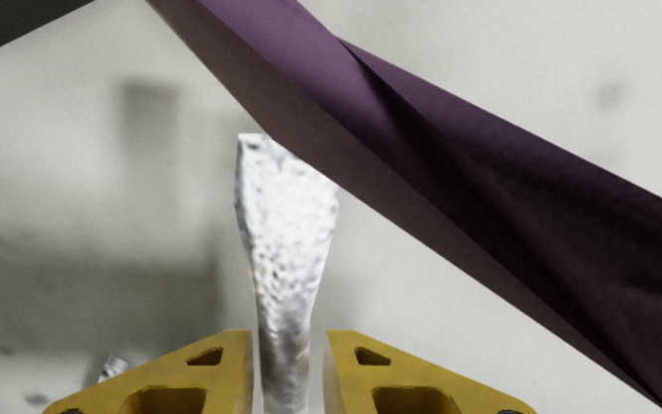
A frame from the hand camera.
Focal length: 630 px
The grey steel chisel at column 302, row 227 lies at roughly 9.2 centimetres from the camera.
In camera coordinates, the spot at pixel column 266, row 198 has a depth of 9.1 centimetres.
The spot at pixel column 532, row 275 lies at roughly 2.6 centimetres from the camera.
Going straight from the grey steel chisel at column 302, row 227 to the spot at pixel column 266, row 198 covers 0.7 centimetres.
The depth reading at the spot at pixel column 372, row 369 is 9.3 centimetres.
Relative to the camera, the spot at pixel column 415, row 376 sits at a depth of 9.1 centimetres.
